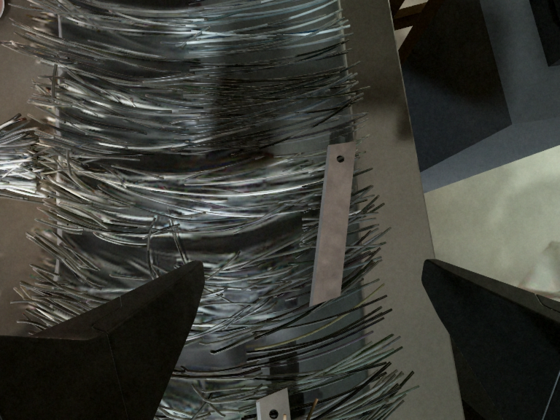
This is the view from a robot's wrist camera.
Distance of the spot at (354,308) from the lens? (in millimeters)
183
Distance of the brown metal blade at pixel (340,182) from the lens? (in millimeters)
177
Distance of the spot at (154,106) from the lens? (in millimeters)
189
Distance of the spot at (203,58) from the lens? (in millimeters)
195
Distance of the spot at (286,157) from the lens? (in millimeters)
188
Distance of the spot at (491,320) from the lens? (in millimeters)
75
